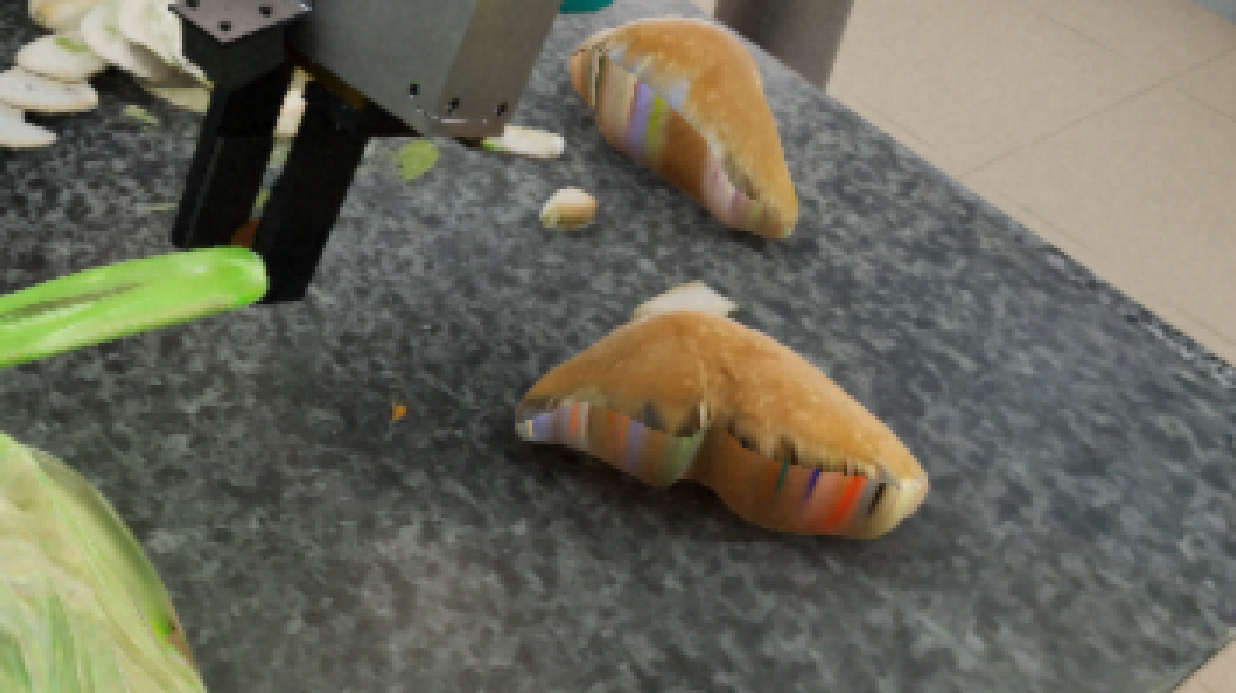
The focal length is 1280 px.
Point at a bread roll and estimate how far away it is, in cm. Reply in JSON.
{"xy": [782, 411], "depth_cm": 46.4}
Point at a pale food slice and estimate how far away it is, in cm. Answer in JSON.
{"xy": [61, 61], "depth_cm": 66.0}
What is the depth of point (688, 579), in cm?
47.8
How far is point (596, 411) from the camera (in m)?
0.484
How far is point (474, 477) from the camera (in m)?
0.502
